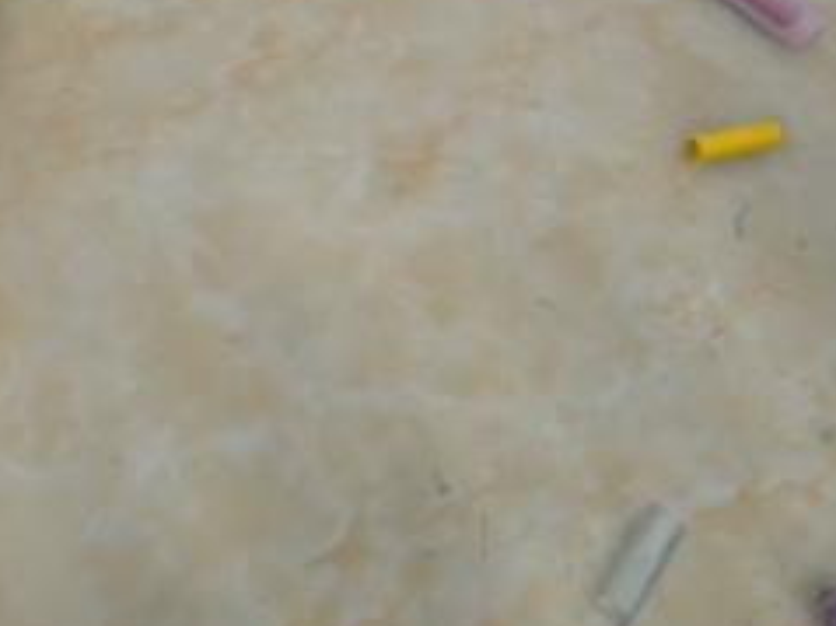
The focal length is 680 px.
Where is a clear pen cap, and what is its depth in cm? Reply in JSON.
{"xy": [641, 575], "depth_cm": 23.0}
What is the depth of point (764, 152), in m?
0.32
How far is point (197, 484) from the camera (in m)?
0.25
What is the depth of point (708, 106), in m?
0.33
